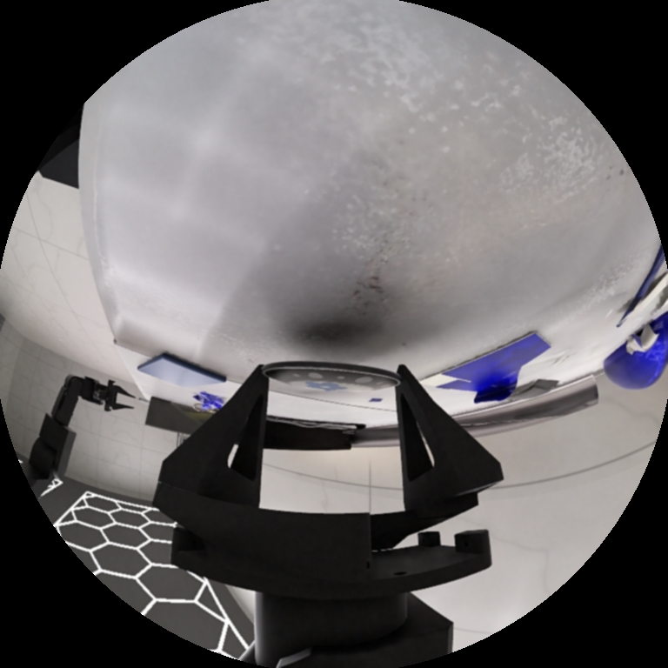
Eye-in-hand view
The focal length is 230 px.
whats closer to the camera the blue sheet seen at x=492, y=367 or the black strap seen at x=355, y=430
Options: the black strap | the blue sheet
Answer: the blue sheet
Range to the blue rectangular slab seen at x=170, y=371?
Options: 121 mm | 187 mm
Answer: 187 mm
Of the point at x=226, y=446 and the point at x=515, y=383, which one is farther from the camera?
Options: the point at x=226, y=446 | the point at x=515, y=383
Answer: the point at x=515, y=383
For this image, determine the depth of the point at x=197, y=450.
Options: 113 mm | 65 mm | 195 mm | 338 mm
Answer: 65 mm
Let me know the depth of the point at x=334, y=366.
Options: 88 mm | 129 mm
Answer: 88 mm
